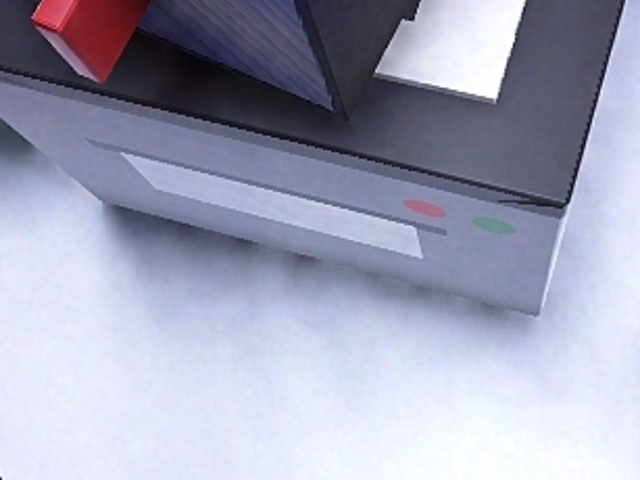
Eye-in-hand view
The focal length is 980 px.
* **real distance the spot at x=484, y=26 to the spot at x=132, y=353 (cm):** 14.5
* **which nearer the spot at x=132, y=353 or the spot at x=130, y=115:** spot at x=130, y=115
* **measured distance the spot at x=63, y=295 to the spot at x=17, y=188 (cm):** 3.7
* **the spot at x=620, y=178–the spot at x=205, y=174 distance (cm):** 11.6
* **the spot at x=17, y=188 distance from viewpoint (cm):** 29.4
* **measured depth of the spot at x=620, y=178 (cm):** 26.5
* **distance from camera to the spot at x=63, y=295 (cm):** 28.3
